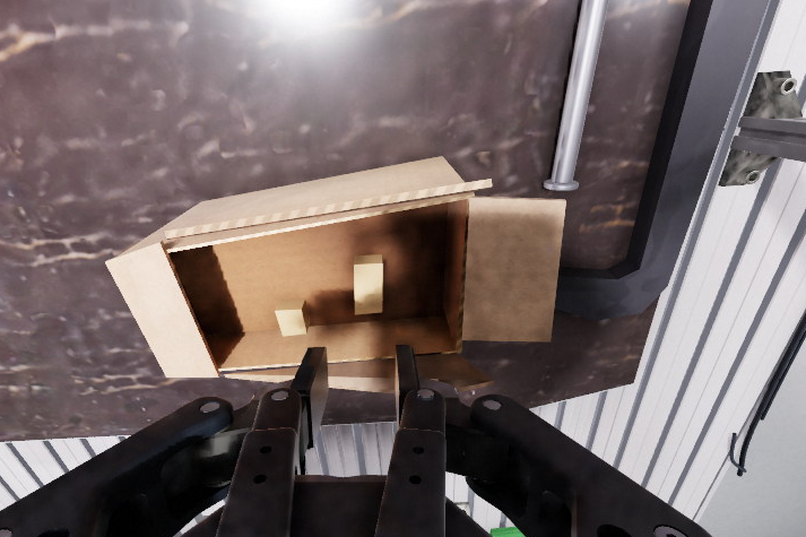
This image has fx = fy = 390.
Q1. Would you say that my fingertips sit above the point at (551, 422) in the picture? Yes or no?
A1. Yes.

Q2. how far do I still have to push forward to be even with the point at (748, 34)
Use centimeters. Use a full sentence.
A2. Along the gripper's pointing direction, the point at (748, 34) lies ahead of the fingertips by 13.4 centimeters.

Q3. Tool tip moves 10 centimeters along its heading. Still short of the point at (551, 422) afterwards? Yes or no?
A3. Yes

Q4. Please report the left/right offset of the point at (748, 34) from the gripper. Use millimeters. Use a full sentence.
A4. Centering the tool tip on the point at (748, 34) calls for a sideways translation of 233 millimeters to the right.

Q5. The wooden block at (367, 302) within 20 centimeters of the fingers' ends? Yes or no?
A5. Yes

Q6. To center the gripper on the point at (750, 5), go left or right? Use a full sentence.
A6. Compared with the jaws, the point at (750, 5) is off to the right.

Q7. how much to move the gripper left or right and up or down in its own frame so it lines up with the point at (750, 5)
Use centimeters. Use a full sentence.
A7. The sideways and vertical offset from the gripper's axis to the point at (750, 5) is 22.7 centimeters to the right and 17.3 centimeters up.

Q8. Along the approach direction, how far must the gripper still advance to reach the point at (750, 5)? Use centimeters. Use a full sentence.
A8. Only counting the approach direction, the point at (750, 5) is forward of the fingertip plane by 13.1 centimeters.

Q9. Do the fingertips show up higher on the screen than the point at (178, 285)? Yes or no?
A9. No.

